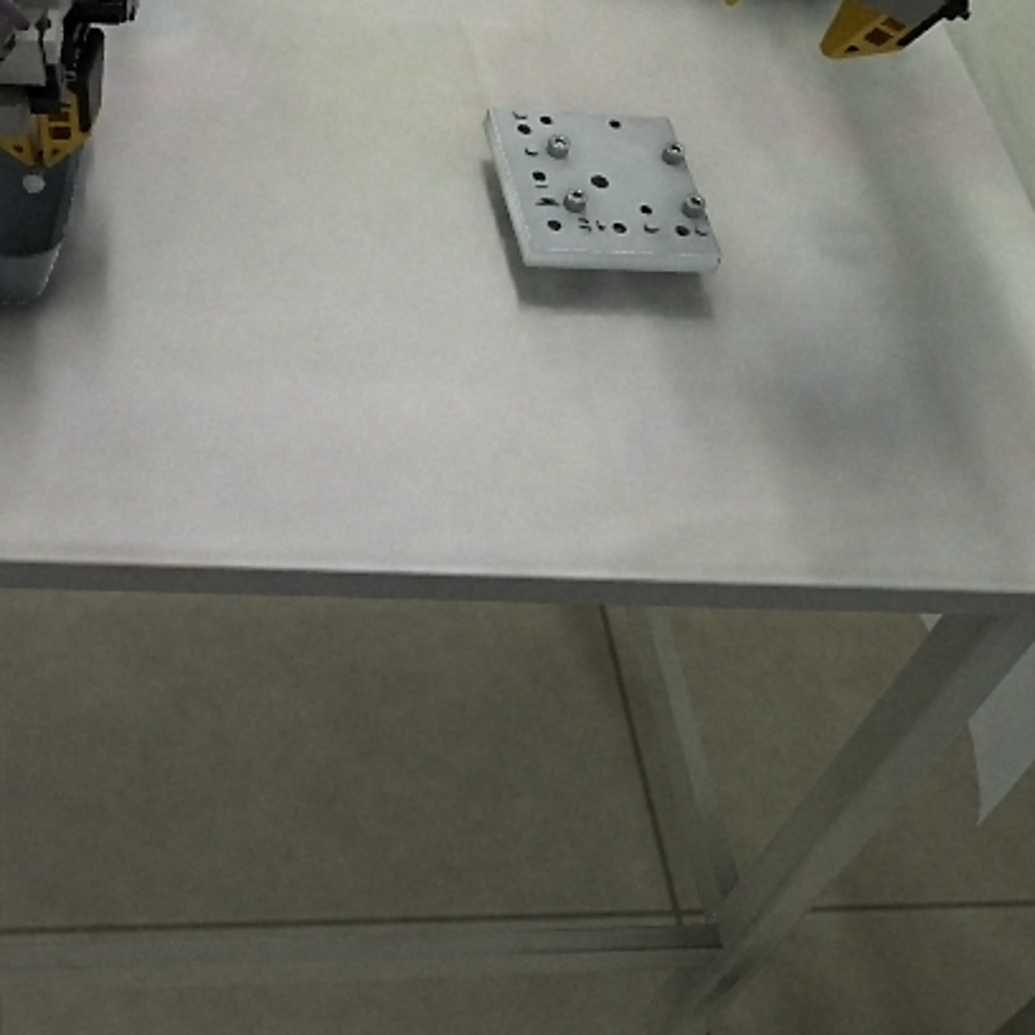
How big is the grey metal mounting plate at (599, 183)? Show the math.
Real span ≈ 11.5 cm
Opposite edges: (502, 186), (697, 193)
Span in the image = √((697 − 502)² + (193 − 186)²) = 195 px
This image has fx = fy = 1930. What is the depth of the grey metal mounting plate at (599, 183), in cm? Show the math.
Distance from the camera = focal length × real span / span in the image = 1930 × 11.5 / 195 = 113.8 cm
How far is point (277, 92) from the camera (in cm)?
117.6
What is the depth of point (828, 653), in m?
1.967
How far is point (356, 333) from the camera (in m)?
1.059
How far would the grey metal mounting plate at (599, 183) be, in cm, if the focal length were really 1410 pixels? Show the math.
Distance from the camera = focal length × real span / span in the image = 1410 × 11.5 / 195 = 83.2 cm
